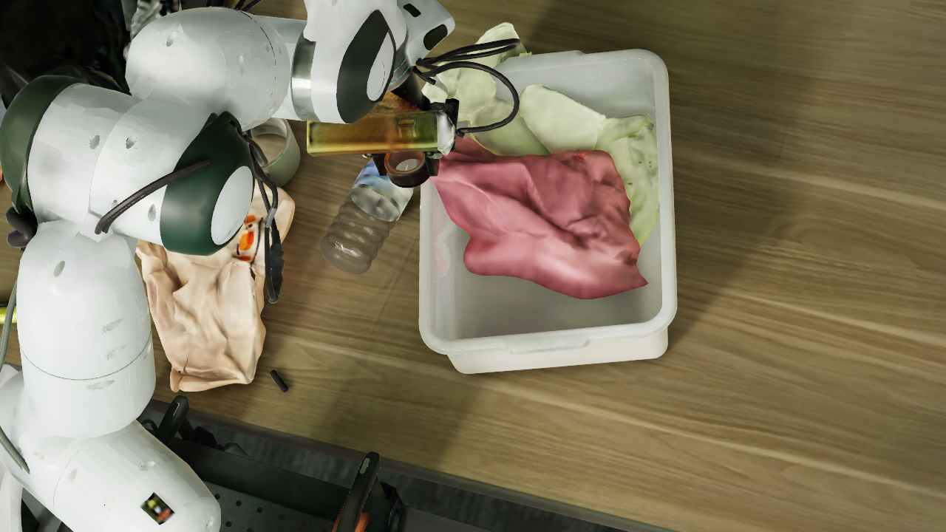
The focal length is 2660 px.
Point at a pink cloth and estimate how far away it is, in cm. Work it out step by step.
Position in the image: (584, 207)
Edge pixels: (444, 208), (631, 229)
Apparent size = √((631 - 444)² + (229 - 208)²) = 188 px
Real size ≈ 20.2 cm
Distance = focal length · real size / apparent size = 2660 · 20.2 / 188 = 285.8 cm
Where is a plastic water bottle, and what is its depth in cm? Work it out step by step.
Position in the image: (381, 208)
Edge pixels: (341, 205), (389, 233)
Apparent size = √((389 - 341)² + (233 - 205)²) = 56 px
Real size ≈ 6.0 cm
Distance = focal length · real size / apparent size = 2660 · 6.0 / 56 = 285.0 cm
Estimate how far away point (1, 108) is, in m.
3.096
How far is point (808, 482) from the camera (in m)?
2.683
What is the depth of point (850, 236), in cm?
282.5
